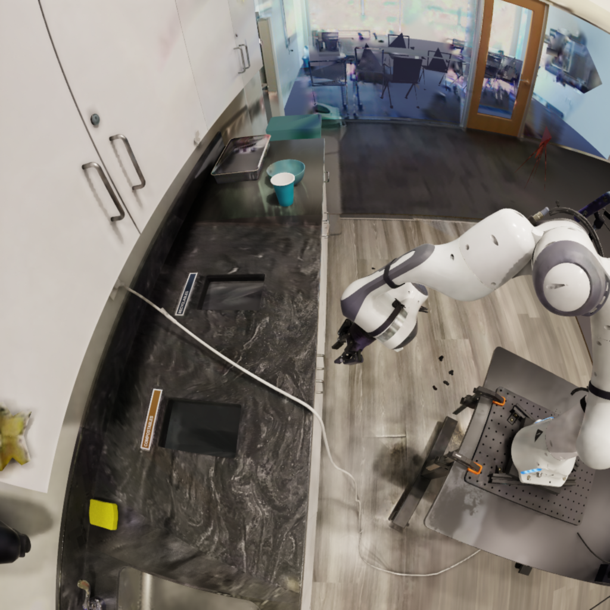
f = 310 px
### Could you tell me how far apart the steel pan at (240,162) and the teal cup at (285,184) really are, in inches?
Just about 21.3 in.

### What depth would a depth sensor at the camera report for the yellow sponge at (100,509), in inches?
Its depth is about 22.7 in.

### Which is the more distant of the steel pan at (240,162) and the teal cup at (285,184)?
the steel pan

